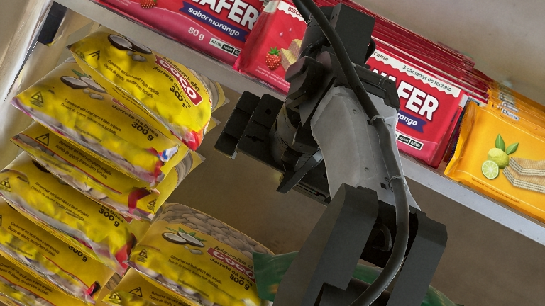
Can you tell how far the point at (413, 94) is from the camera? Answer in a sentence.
I'd say 1.87 meters.
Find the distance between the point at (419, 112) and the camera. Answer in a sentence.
The depth is 1.86 meters.
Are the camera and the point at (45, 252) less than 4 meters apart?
yes
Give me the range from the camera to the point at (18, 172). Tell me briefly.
1.95 meters.
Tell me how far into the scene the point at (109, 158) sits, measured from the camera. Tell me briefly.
1.91 meters or so.
